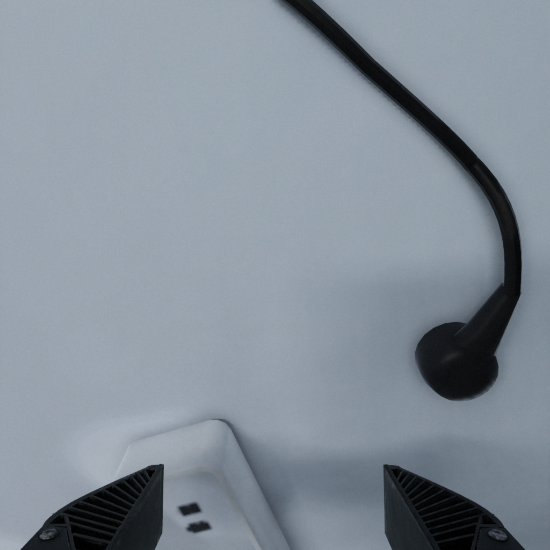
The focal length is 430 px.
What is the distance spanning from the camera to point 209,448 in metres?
0.207

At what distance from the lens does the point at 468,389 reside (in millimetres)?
194

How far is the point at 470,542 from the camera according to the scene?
4.65 inches

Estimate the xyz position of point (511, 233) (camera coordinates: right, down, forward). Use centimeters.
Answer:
(9.5, -1.6, 17.1)

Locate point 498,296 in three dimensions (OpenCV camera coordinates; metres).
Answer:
(0.094, 0.009, 0.180)

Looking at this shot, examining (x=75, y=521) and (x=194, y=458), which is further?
(x=194, y=458)

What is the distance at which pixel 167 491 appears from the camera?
203mm

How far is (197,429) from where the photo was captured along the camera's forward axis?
22.2cm

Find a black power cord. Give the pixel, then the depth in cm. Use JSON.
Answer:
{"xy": [482, 175], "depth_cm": 17.0}

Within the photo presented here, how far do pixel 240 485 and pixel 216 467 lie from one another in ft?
0.084

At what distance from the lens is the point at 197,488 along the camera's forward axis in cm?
20.2

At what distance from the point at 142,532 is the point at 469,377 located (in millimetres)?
146

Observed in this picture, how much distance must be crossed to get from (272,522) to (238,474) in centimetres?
5.2

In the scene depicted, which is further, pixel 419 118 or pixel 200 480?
pixel 200 480

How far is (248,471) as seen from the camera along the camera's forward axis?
9.22 inches

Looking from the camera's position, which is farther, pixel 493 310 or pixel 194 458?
pixel 194 458

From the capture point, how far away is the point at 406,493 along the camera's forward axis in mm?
144

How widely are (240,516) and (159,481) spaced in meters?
0.070
